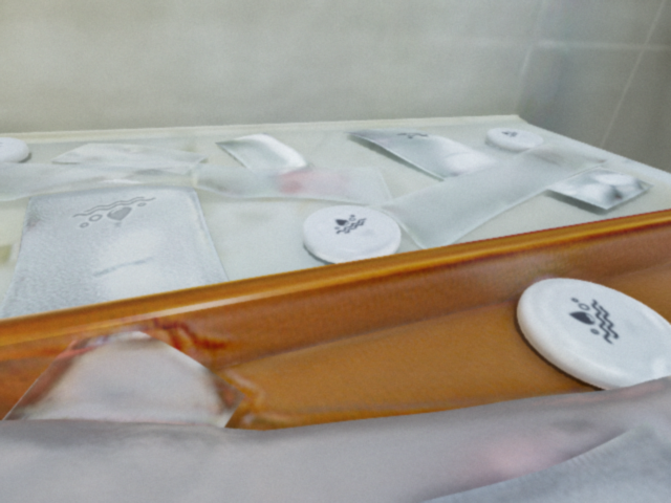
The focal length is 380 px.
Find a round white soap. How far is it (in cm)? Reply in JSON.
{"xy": [339, 232], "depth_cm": 15.6}
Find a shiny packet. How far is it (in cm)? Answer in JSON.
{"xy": [620, 184], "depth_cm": 22.3}
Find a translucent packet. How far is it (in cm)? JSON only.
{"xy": [344, 178], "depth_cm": 20.7}
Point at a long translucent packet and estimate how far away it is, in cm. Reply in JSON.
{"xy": [453, 217], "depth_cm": 18.4}
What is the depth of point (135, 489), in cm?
5.8
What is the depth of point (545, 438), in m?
0.075
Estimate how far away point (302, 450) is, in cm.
7.2
